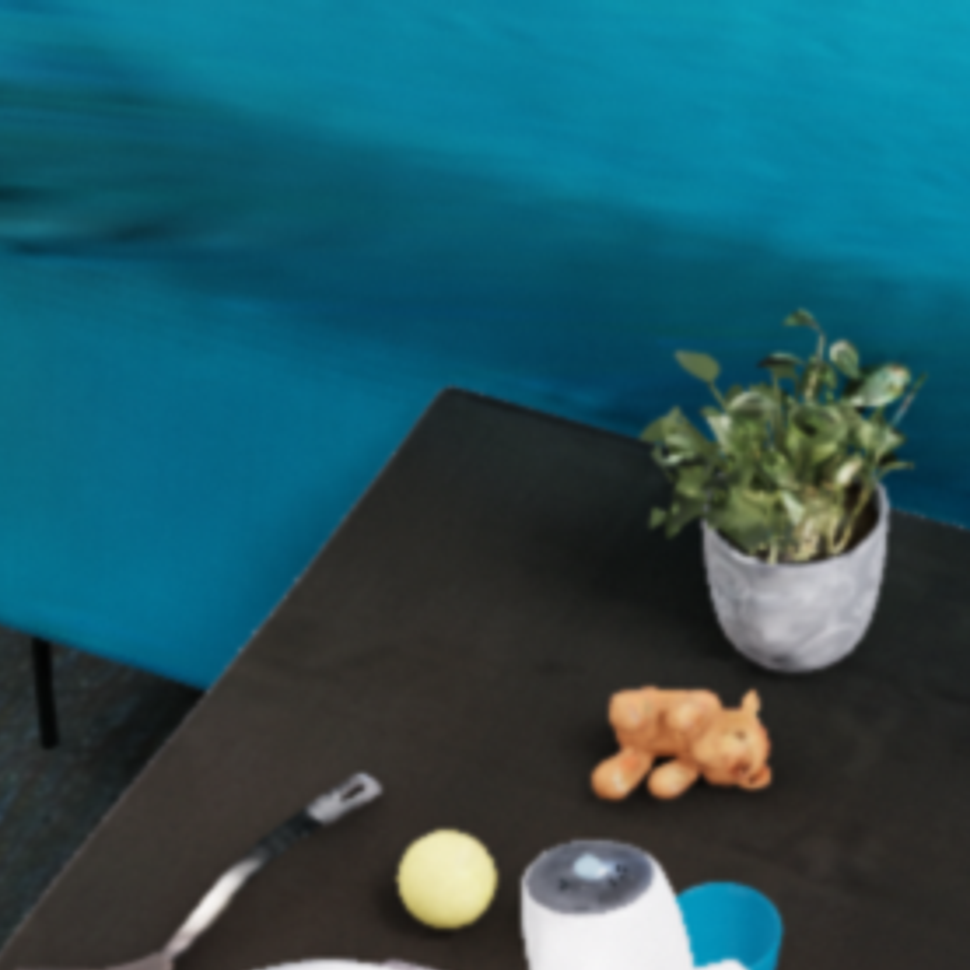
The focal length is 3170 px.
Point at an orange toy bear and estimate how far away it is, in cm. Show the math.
Pixel: (691, 733)
Edges: (620, 742), (766, 742)
Span in the image = 766 - 620 = 146 px
Real span: about 10.2 cm
Distance from the camera = focal length * real span / span in the image = 3170 * 10.2 / 146 = 221.5 cm
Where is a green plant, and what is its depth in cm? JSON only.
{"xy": [761, 572], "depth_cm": 218.2}
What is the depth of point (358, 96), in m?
2.276
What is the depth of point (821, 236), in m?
2.171
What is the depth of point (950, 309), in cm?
217.2
